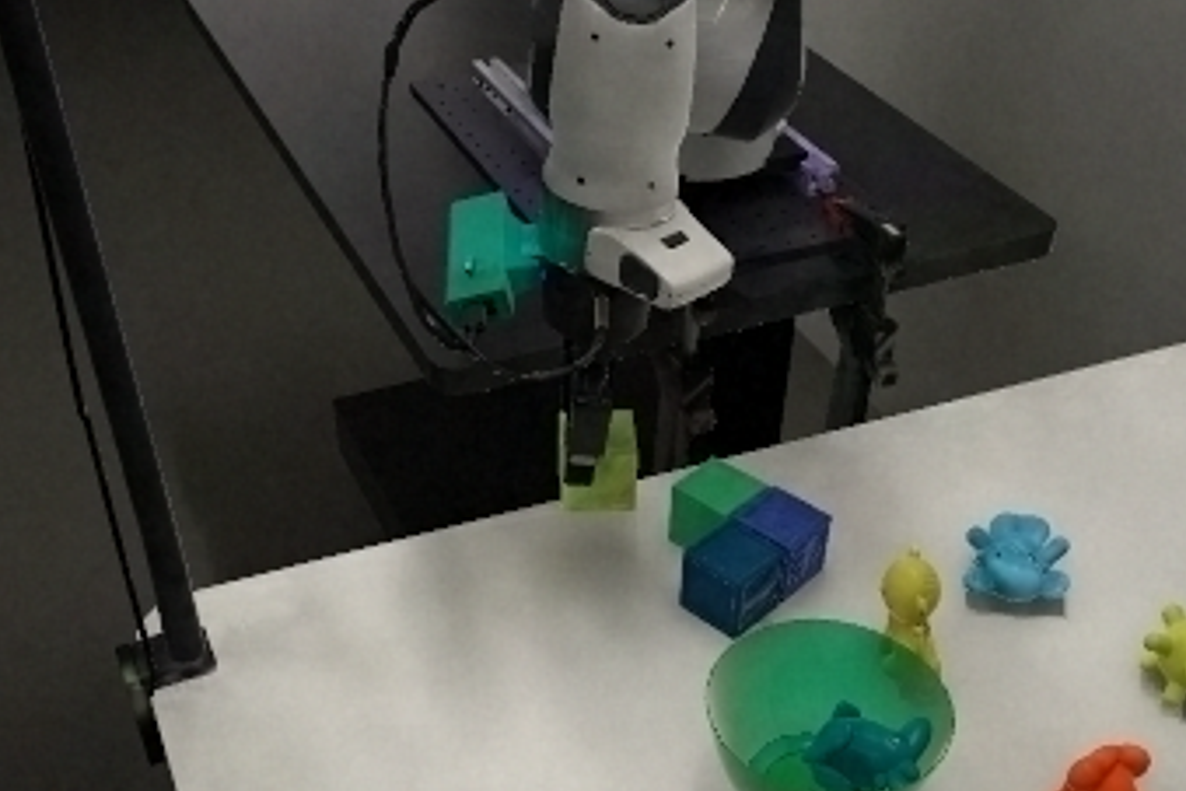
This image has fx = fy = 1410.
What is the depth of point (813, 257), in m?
1.226
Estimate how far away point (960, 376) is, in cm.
208.8
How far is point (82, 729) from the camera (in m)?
1.767
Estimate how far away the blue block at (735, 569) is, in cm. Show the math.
Physical size ≈ 7.3 cm
Edge pixels: (704, 622), (756, 535)
Size in the image = √((756 − 704)² + (622 − 535)²) = 101 px
Distance from the camera = focal length × physical size ÷ size in the image = 1410 × 7.3 ÷ 101 = 101.9 cm
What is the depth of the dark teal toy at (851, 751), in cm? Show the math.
Physical size ≈ 6.6 cm
Edge pixels: (812, 743), (916, 765)
Size in the image = √((916 − 812)² + (765 − 743)²) = 106 px
Distance from the camera = focal length × physical size ÷ size in the image = 1410 × 6.6 ÷ 106 = 87.8 cm
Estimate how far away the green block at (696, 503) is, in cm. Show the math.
Physical size ≈ 6.9 cm
Edge pixels: (668, 524), (741, 472)
Size in the image = √((741 − 668)² + (524 − 472)²) = 90 px
Distance from the camera = focal length × physical size ÷ size in the image = 1410 × 6.9 ÷ 90 = 108.1 cm
